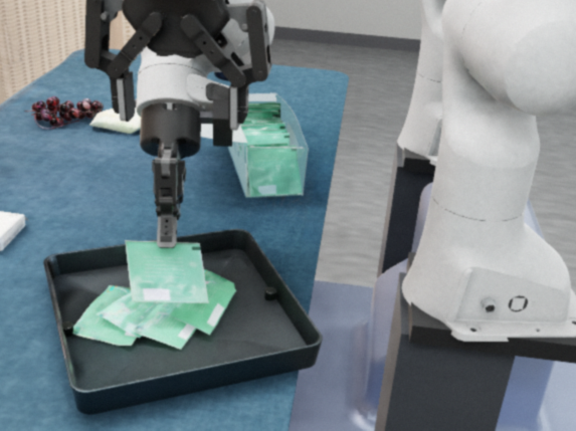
Does the width of the green sachet seen at 182,275 exceed 4in?
Answer: Nope
Give the 3D distance separating the green sachet seen at 182,275 and the small white tissue pack seen at 5,228. Measure in inches.
Answer: 12.2in
closest to cam between the small white tissue pack seen at 5,228 and the black tray seen at 247,350?
Answer: The black tray
